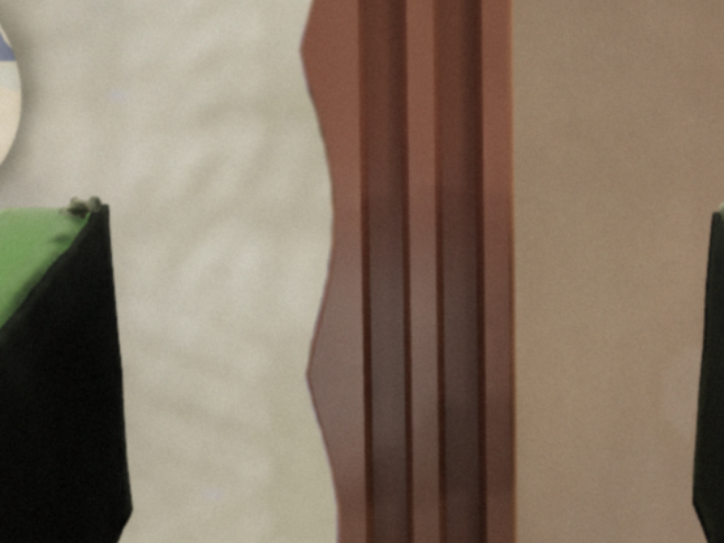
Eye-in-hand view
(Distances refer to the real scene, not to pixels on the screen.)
the point at column 31, row 76 → the point at column 453, row 123 length: 22.2 cm
farther target (the point at column 453, row 123, the point at column 31, row 76): The point at column 31, row 76
depth at the point at column 268, row 166: 31.9 cm
